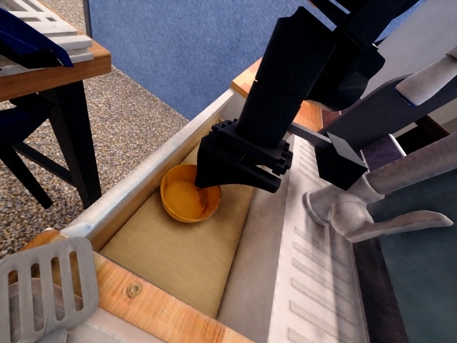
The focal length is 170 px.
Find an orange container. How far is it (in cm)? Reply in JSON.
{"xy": [195, 204], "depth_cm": 24.6}
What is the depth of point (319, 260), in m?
0.183
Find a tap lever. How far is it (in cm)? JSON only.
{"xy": [344, 222], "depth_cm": 16.7}
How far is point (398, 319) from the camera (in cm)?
15.1
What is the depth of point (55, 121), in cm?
24.7
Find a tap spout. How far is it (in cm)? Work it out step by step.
Pixel: (435, 152)
Edge pixels: (410, 153), (423, 180)
Size in pixels = sqrt((423 - 410)^2 + (180 - 153)^2) = 30 px
True size ≈ 2.6 cm
Depth = focal length * true size / size in pixels = 170 * 2.6 / 30 = 14.7 cm
